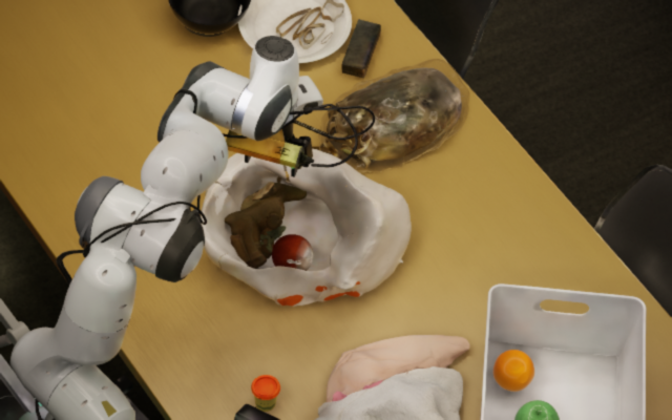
Operator: Pixel column 243, row 301 is how far from the camera in feet? Format: JSON
Robot: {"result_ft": 14.2}
Operator: what's the real distance the dark grey block at column 356, row 49 to pixel column 522, row 266
Measure in feet. Format: JSON
Robot: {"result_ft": 1.9}
Operator: How far off is pixel column 507, row 312 from pixel column 117, row 123 in feet? Format: JSON
Robot: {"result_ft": 2.9}
Operator: I want to know how far pixel column 196, row 20 is from pixel column 455, row 357. Measure in feet. Format: JSON
Robot: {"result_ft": 3.1}
Operator: How far away does the dark grey block at column 356, row 49 sit from the point where this was shot in feet? Format: JSON
Robot: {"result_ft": 15.3}
Operator: the depth at pixel column 121, row 71 in feet? Format: JSON
Robot: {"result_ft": 15.2}
Operator: depth of pixel column 507, row 312
Measure in feet. Format: JSON
Robot: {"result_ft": 13.9}
Operator: Estimate the camera's range to pixel column 196, row 20. Measure in feet. Format: JSON
Robot: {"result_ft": 15.5}
